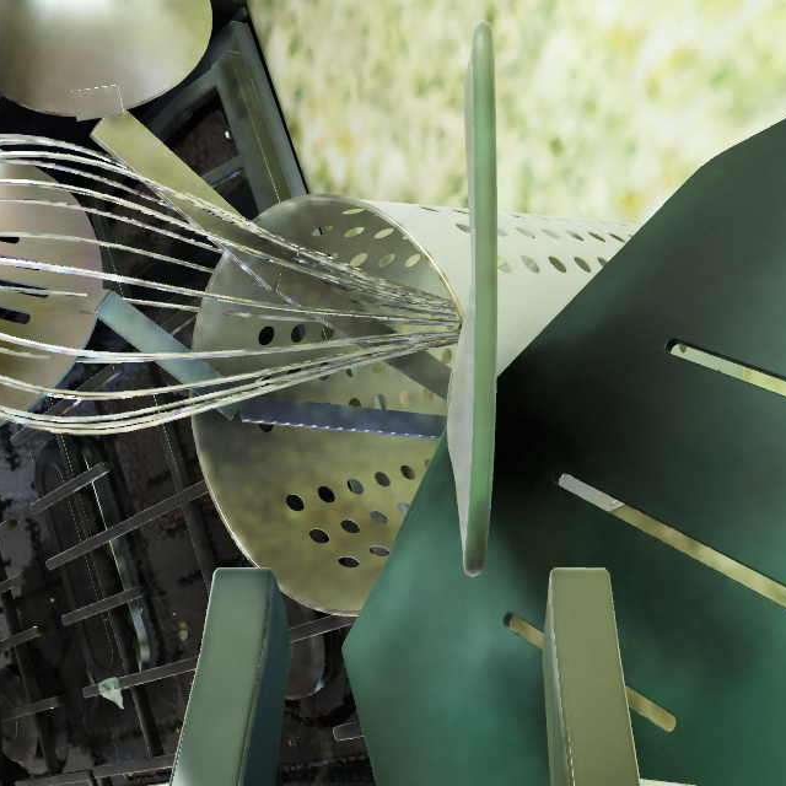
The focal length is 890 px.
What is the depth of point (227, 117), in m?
0.510
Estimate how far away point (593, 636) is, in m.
0.103
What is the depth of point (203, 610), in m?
0.662
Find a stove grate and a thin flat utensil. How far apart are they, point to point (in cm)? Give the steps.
Stove grate: at (68, 452), depth ≈ 66.2 cm
Thin flat utensil: at (478, 143), depth ≈ 11.5 cm
Offset across the image ≈ 29.7 cm
Depth offset = 66.2 - 11.5 = 54.7 cm
Straight-line distance = sqrt(offset across the image^2 + depth offset^2) = sqrt(29.7^2 + 54.7^2) = 62.2 cm
